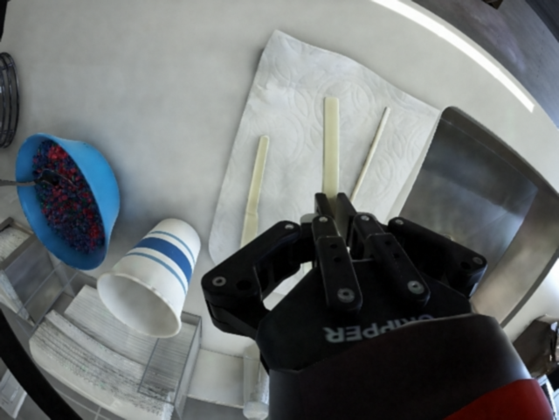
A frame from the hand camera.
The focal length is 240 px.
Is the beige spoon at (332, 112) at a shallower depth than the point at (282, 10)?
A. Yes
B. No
A.
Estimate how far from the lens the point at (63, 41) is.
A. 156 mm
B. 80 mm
A.
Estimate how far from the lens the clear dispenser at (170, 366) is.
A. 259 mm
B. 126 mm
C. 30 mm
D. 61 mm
A.
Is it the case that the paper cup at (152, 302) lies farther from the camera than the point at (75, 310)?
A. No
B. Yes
A.
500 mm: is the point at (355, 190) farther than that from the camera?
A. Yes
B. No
B.
